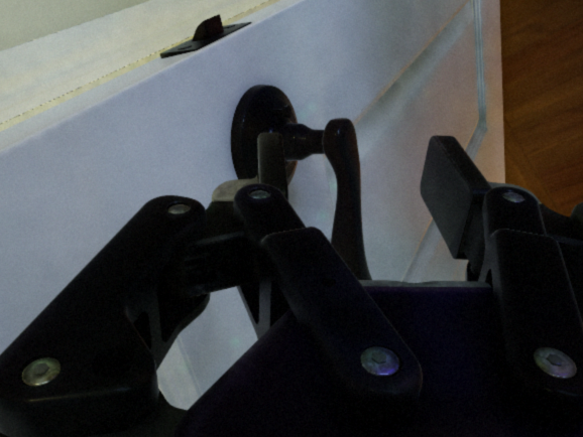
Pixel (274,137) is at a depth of 157 mm.
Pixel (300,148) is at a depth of 288 mm.
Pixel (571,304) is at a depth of 89 mm.
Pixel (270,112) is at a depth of 291 mm.
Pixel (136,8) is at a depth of 681 mm.
